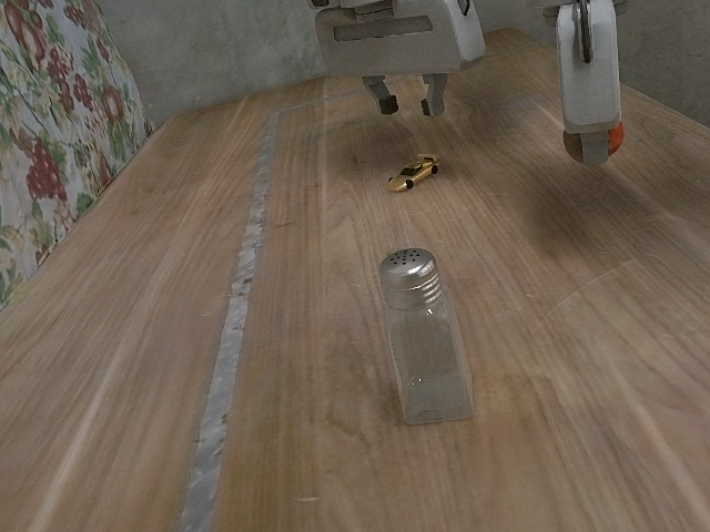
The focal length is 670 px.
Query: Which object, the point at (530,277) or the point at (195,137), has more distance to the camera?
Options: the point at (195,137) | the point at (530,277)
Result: the point at (195,137)
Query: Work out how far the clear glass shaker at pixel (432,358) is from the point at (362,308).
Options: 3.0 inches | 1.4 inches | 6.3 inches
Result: 6.3 inches
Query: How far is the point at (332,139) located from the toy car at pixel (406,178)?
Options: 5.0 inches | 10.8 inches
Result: 10.8 inches
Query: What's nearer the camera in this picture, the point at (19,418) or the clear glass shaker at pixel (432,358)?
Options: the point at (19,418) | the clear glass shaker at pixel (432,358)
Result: the clear glass shaker at pixel (432,358)
